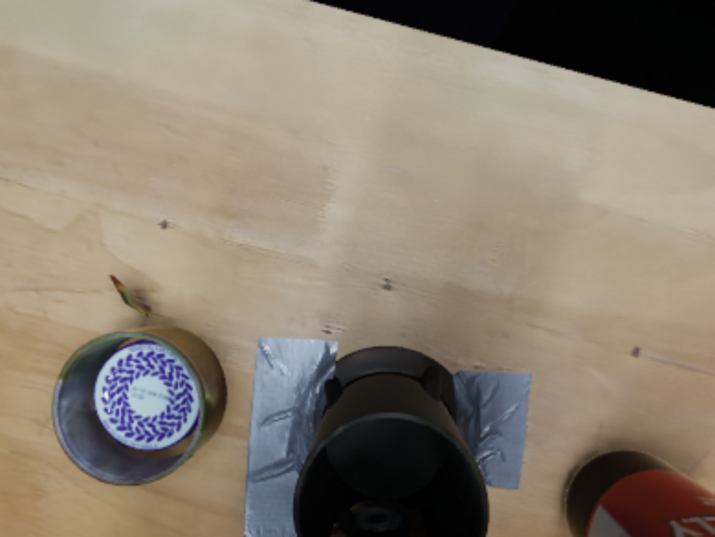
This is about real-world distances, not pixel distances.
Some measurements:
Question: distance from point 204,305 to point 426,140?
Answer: 16.5 centimeters

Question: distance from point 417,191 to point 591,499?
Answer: 19.3 centimeters

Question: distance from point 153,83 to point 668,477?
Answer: 35.3 centimeters

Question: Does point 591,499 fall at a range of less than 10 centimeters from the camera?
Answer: no

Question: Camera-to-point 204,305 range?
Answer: 20.2 centimeters

